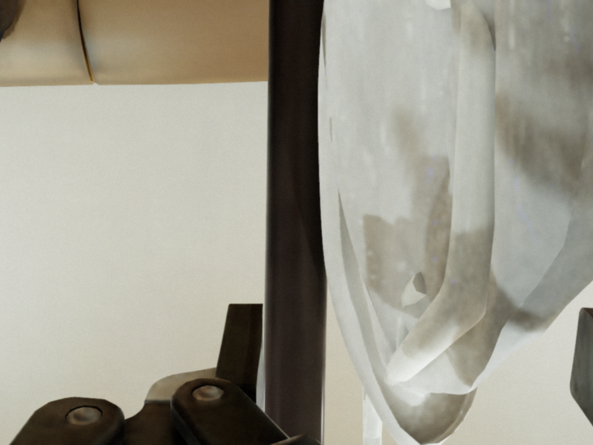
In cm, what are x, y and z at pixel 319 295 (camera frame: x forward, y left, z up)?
(21.1, -0.7, -2.1)

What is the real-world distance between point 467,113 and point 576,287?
1.01 inches

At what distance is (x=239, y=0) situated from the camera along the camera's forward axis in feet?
6.177

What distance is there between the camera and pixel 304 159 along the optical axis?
0.206 m

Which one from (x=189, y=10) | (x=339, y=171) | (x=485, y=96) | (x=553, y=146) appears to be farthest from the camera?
(x=189, y=10)

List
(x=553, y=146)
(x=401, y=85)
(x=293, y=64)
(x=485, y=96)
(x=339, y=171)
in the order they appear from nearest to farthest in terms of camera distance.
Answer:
1. (x=553, y=146)
2. (x=485, y=96)
3. (x=401, y=85)
4. (x=339, y=171)
5. (x=293, y=64)

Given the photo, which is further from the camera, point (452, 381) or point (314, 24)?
point (314, 24)

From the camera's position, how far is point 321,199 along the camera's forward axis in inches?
7.32

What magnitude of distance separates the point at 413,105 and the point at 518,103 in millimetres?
71

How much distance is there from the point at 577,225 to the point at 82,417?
0.075 m

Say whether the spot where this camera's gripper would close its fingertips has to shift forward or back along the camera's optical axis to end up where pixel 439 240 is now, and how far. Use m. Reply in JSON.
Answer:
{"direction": "back", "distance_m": 0.050}

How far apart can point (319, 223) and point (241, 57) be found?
1819 millimetres

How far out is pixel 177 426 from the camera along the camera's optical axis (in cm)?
11.0

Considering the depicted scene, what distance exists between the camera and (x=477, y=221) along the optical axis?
9.1cm

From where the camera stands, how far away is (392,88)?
14.0 centimetres

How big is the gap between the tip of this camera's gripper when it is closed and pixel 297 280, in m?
0.050

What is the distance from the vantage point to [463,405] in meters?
0.224

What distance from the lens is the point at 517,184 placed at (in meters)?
0.069

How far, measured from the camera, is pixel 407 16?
0.422ft

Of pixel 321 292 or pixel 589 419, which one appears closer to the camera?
pixel 589 419

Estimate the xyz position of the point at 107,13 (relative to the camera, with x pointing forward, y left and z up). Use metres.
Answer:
(1.945, 0.515, 0.570)

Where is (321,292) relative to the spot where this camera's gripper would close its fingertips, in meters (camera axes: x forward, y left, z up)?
(0.045, 0.019, 0.005)

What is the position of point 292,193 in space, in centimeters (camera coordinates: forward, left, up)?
(20.7, 0.1, 0.8)

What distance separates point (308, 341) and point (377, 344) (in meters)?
0.031

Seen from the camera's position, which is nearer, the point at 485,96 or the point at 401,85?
the point at 485,96

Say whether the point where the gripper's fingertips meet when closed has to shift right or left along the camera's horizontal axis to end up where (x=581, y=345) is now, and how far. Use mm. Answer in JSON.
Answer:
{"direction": "right", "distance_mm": 35}
